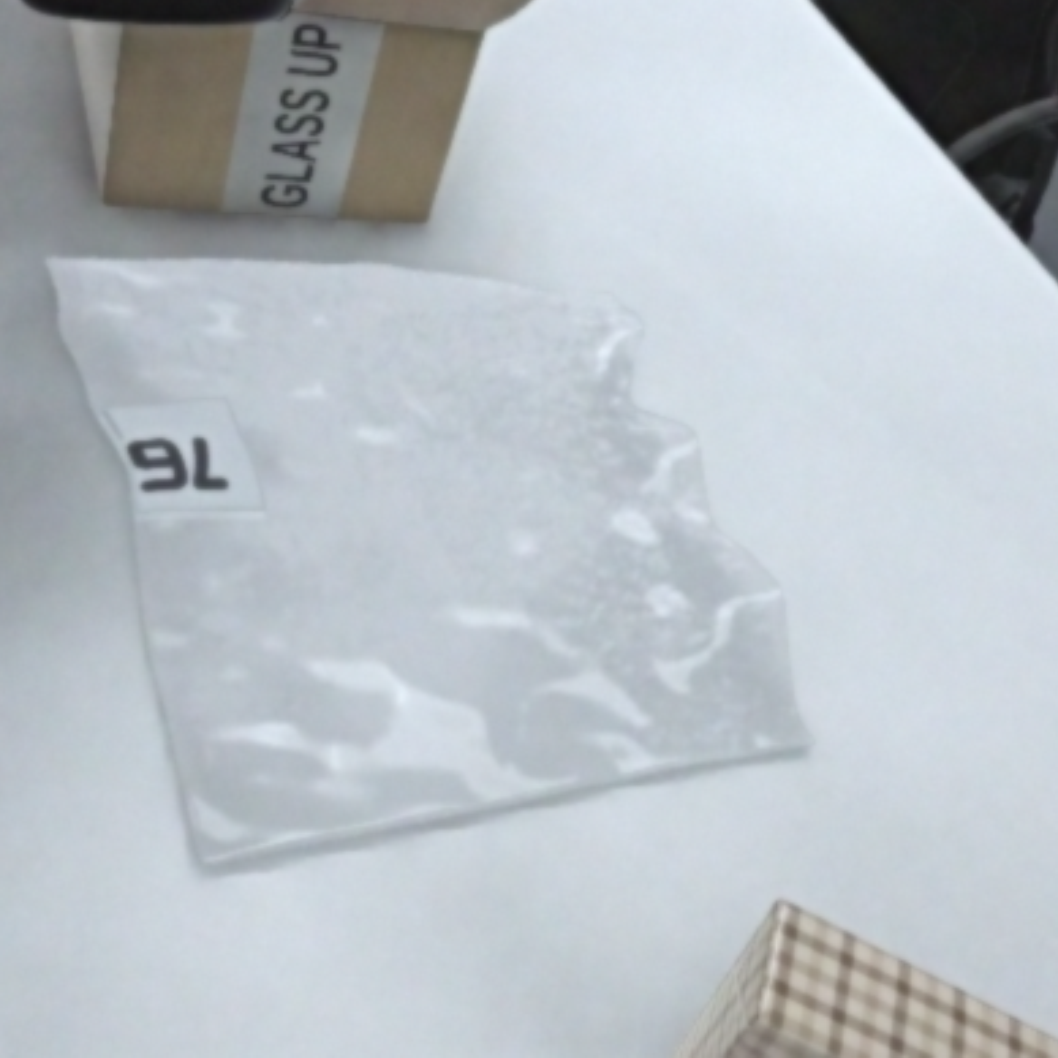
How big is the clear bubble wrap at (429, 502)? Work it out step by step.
True size ≈ 22.1 cm
Endpoints: (136, 561), (698, 448)
Size in pixels = √((698 - 136)² + (561 - 448)²) = 573 px
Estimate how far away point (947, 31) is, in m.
1.603
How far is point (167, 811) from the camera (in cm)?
38.8
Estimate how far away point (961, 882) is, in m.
0.466
